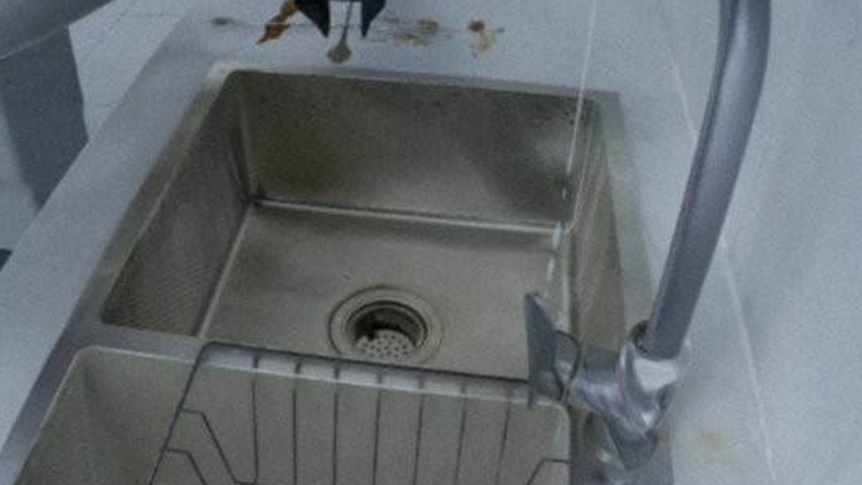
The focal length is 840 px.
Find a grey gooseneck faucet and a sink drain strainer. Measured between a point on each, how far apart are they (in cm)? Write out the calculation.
Grey gooseneck faucet: at (644, 393), depth ≈ 44.6 cm
Sink drain strainer: at (411, 333), depth ≈ 84.5 cm
Difference across the image ≈ 10.9 cm
Depth difference = 84.5 - 44.6 = 39.9 cm
Distance = √(difference across the image² + depth difference²) = √(10.9² + 39.9²) = 41.4 cm
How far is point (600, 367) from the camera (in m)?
0.467
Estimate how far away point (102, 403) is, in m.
0.606
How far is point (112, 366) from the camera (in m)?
0.579
